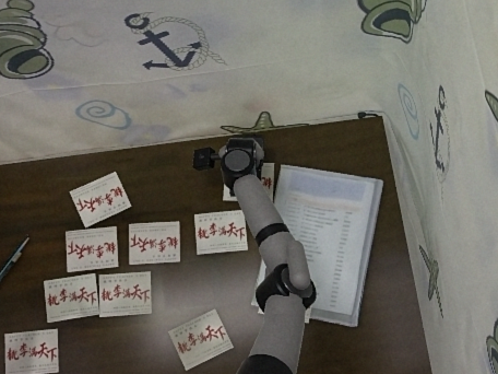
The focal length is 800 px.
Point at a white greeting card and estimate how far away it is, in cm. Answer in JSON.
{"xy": [123, 291], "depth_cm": 168.4}
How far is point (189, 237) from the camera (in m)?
1.72
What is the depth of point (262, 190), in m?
1.46
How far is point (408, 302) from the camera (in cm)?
169.1
